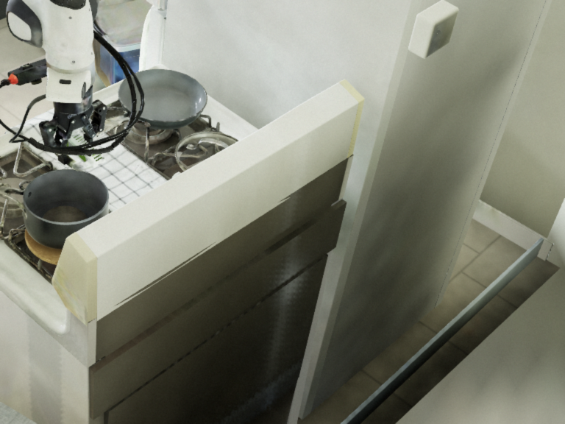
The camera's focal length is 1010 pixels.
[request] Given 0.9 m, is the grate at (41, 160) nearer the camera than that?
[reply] nope
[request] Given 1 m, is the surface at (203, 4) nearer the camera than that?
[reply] nope
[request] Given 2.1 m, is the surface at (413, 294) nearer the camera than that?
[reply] nope
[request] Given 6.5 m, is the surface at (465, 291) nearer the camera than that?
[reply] yep
